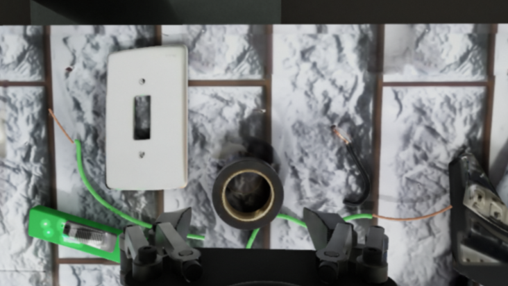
To reach the white cover plate at pixel [126, 78], the hand has to go left.
The displacement from the fingertips to the black tape roll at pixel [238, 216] in the end-effector frame is 0.6 centimeters to the left, 1.8 centimeters down and 4.2 centimeters forward.
The gripper-frame move from the fingertips to the green wire at pixel [81, 171] is 13.7 centimeters to the left, 1.6 centimeters up and 5.3 centimeters forward.
The left/right gap between the gripper fingers and the point at [488, 198] measures 19.3 centimeters to the right.
